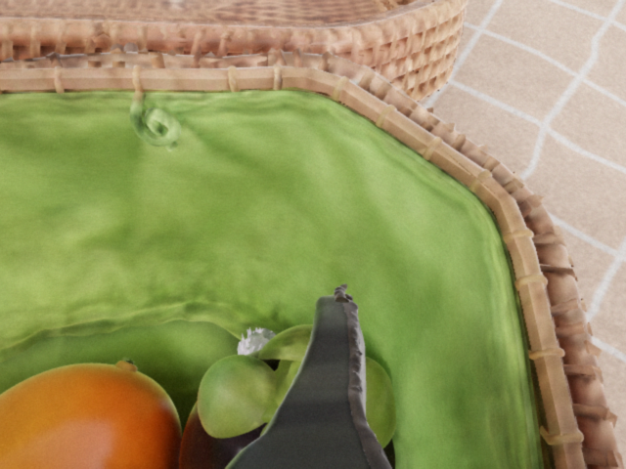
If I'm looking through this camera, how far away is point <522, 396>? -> 5.0 inches
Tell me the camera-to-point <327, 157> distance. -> 6.8 inches
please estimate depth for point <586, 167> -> 12.1 inches
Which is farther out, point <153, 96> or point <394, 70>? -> point <394, 70>
